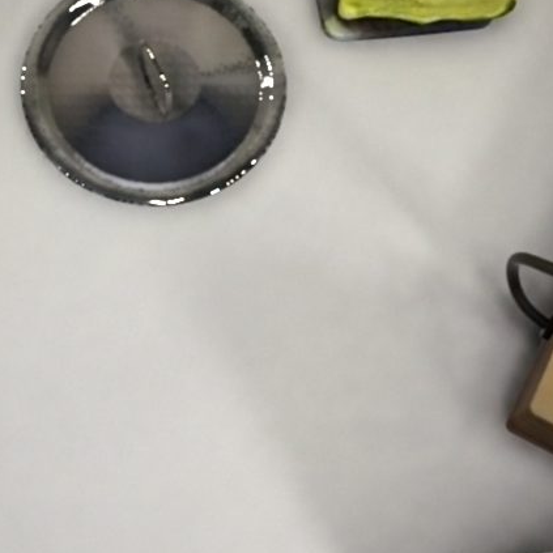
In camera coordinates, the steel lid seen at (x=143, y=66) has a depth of 459 millimeters.
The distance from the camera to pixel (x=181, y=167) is 451 millimeters.
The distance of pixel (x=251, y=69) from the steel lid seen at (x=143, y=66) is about 41 millimeters.
